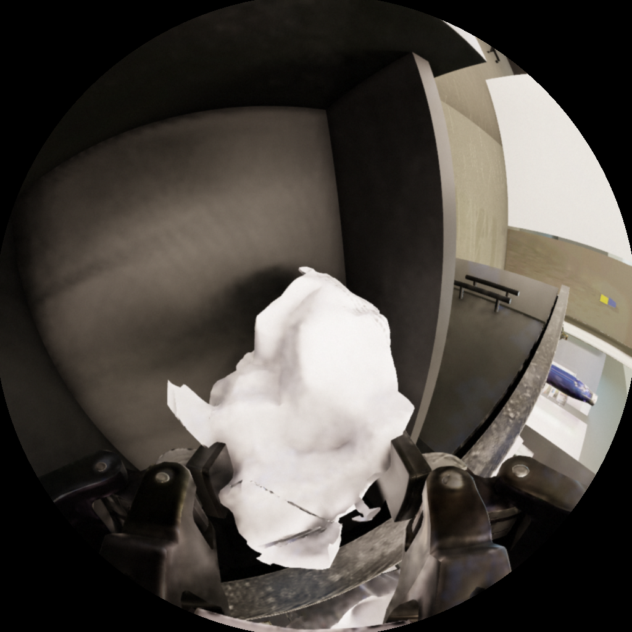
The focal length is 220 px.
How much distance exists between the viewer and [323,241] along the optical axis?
14.7 centimetres

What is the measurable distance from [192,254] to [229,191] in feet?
0.140

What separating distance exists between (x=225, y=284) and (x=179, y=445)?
0.152m

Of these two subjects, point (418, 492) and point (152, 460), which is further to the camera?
point (152, 460)

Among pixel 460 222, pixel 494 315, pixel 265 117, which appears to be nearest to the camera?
pixel 265 117

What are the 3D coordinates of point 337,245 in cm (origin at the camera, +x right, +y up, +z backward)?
(1.5, 5.0, -15.3)

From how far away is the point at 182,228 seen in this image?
0.105 m

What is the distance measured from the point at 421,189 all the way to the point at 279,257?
93mm

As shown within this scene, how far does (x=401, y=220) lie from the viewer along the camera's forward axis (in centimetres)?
9.8

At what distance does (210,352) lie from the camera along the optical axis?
0.452ft

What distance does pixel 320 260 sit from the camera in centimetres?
15.1

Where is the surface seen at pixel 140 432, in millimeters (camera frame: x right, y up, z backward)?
(-149, -99, -128)

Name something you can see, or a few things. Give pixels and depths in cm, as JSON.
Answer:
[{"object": "blue bottle", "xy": [558, 379], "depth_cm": 38.6}, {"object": "crumpled white paper", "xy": [310, 342], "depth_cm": 6.0}]

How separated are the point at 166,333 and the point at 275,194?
0.111m

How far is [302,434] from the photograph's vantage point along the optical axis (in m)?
0.066

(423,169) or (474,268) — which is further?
(474,268)

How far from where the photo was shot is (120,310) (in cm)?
10.0

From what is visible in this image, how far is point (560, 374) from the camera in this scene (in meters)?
0.387
